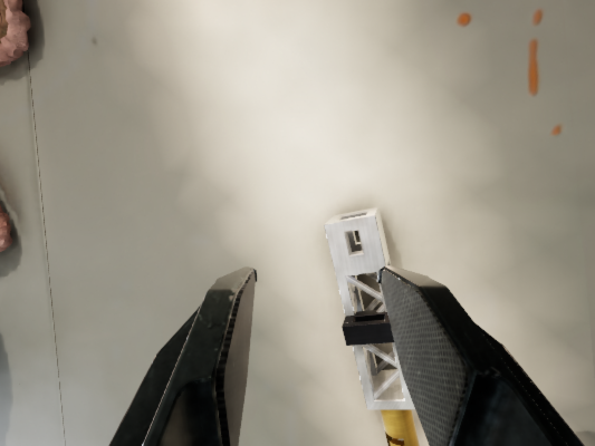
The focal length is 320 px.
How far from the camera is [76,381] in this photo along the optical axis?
0.240m

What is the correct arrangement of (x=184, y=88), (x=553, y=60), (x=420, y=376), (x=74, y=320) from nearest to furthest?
(x=420, y=376) → (x=553, y=60) → (x=184, y=88) → (x=74, y=320)

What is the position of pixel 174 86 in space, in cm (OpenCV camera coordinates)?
(-6.4, -7.1, 16.8)

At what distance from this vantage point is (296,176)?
0.157 meters

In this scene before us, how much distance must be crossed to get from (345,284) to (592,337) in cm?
10.7

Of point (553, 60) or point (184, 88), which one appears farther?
point (184, 88)

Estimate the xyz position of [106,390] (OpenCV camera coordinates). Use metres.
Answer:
(-0.136, 0.120, 0.232)

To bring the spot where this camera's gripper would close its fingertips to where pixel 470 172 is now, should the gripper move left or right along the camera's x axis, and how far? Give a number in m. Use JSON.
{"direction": "right", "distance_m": 0.068}

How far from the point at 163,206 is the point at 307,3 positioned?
0.128 metres

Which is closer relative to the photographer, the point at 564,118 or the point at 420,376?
the point at 420,376

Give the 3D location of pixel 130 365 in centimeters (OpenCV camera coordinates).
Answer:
(-11.3, 9.7, 22.0)

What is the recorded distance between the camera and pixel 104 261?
208 mm

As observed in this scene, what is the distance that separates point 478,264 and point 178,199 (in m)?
0.157

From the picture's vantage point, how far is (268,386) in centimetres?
18.8

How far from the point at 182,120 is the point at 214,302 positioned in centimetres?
13.2

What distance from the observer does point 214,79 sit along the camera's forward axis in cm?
16.0

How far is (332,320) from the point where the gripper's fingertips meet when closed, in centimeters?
7.2

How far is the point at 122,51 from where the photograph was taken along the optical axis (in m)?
0.173

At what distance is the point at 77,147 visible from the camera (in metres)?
0.196

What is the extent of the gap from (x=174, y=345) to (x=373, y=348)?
0.099 meters

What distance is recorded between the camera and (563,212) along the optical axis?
125 mm

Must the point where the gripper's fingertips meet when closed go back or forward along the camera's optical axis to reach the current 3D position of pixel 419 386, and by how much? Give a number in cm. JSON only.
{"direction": "back", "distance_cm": 3.2}

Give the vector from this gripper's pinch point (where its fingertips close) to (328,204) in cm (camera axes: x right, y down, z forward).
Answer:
(0.9, -2.6, 5.0)

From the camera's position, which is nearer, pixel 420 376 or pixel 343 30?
pixel 420 376

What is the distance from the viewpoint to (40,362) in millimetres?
249

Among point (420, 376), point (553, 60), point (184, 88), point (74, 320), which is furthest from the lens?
point (74, 320)

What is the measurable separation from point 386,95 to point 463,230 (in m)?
0.068
